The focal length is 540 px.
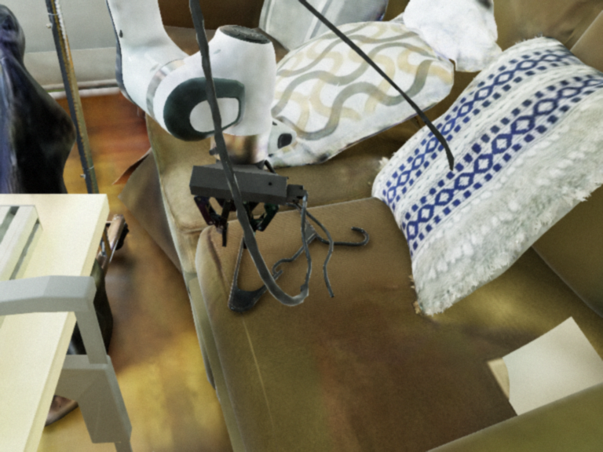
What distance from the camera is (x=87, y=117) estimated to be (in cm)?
220.6

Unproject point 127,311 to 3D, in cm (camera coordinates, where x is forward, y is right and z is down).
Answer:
(144.2, -46.7, 22.9)

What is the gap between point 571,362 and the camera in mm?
800

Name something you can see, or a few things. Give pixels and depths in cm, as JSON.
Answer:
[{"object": "black clothes hanger", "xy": [246, 302], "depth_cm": 84.2}, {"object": "metal clothing rack", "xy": [63, 45], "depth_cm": 105.4}]

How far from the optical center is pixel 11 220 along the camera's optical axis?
0.550 m

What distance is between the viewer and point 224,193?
73.1 cm

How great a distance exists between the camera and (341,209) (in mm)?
1077

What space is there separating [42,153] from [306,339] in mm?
598

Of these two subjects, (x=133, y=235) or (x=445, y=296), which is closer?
(x=445, y=296)

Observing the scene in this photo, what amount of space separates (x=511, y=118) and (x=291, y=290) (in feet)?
1.510

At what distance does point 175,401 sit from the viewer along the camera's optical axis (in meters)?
1.246

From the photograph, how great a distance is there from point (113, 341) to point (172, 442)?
0.328 meters

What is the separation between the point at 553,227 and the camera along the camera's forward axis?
92.1 cm

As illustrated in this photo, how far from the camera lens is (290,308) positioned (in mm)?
851

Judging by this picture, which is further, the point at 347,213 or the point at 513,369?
the point at 347,213

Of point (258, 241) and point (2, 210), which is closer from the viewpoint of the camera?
point (2, 210)

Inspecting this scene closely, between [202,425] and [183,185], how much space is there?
543 millimetres

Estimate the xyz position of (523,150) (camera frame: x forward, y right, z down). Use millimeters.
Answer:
(830, 343, -117)
